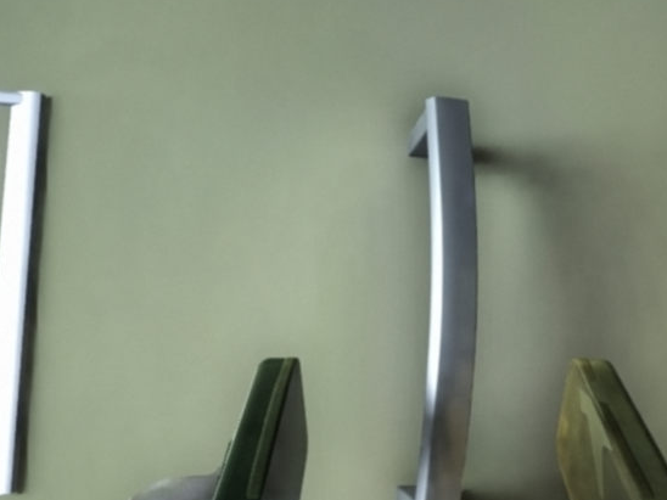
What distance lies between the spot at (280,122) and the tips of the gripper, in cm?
roughly 7.9 cm
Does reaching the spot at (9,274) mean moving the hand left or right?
left
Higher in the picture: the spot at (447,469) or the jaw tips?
the jaw tips
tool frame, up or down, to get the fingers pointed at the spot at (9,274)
up
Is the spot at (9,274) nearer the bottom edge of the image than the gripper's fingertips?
no
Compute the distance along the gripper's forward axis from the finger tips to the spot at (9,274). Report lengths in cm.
roughly 2.9 cm
